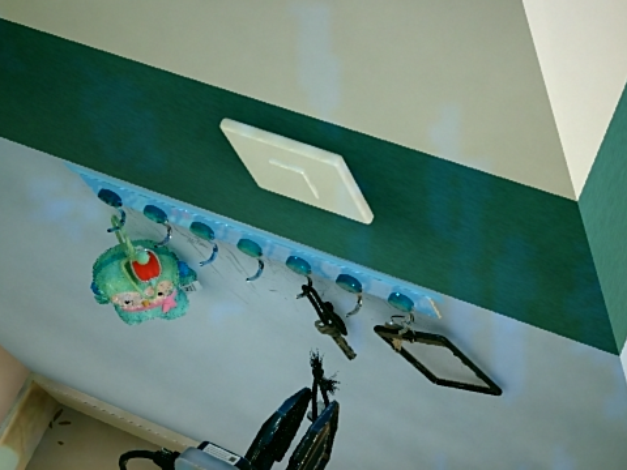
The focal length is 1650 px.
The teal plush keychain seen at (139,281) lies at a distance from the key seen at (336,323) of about 0.2 m.
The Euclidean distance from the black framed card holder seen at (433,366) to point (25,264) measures 0.6 m.
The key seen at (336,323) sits 1.3 m from the camera.
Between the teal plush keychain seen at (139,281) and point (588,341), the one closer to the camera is point (588,341).
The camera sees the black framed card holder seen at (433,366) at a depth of 1.3 m.
